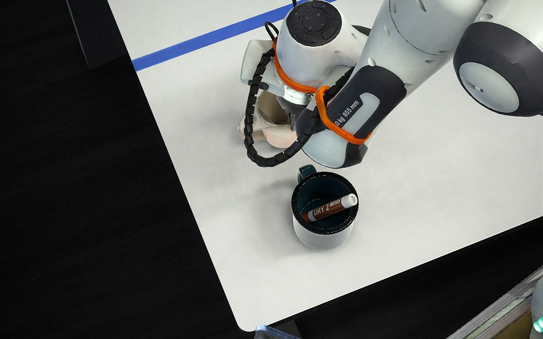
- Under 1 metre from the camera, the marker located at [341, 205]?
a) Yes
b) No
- b)
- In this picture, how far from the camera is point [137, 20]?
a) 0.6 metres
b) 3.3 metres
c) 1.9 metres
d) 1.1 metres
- c)
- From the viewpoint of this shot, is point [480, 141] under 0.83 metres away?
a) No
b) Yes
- a)
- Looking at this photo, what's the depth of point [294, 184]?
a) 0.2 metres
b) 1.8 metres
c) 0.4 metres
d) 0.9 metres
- b)
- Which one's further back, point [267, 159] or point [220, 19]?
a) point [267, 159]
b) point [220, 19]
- b)
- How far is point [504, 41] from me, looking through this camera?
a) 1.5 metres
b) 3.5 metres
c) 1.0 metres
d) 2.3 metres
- c)
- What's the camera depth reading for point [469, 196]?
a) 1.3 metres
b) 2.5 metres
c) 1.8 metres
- c)
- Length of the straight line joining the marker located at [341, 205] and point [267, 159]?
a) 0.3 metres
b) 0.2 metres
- a)
